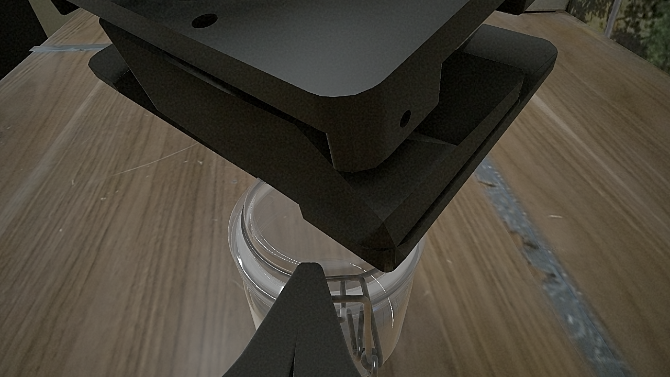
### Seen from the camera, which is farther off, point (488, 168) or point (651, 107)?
point (651, 107)

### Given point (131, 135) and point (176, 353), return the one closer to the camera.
point (176, 353)

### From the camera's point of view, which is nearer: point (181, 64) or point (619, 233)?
point (181, 64)

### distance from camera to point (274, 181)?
2.7 inches

